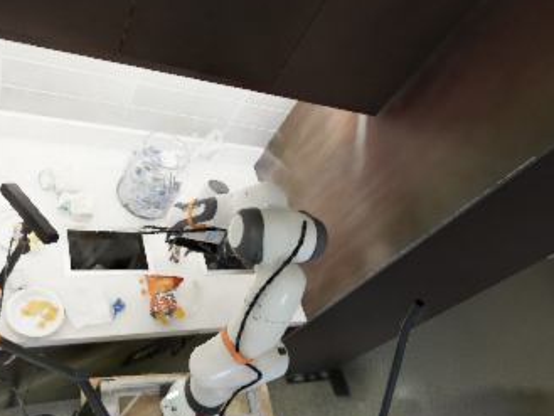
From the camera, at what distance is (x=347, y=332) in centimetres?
208.6

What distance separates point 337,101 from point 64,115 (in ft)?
2.935

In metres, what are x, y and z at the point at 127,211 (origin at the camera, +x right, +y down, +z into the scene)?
(-0.533, 0.019, 1.577)

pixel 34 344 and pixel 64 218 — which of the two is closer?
pixel 34 344

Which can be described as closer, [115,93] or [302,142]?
[115,93]

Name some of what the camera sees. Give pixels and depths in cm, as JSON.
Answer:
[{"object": "white napkin", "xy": [76, 302], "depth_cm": 127.8}, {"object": "large jar", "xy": [143, 182], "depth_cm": 146.7}, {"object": "white plate", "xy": [14, 307], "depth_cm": 116.9}]

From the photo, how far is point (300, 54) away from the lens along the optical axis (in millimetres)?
1232

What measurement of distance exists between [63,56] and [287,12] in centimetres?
70.3

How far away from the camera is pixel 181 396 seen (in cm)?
117.8

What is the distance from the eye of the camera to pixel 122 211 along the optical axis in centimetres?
157.1

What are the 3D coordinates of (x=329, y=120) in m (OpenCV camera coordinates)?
(0.164, -0.287, 1.712)

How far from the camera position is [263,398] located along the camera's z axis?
146.7cm

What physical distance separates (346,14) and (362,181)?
53.2 centimetres

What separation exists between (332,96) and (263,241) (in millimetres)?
629

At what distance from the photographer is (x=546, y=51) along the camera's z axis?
1158 mm

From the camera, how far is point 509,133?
1.198 metres

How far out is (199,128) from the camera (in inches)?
71.35

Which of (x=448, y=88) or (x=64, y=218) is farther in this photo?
(x=64, y=218)
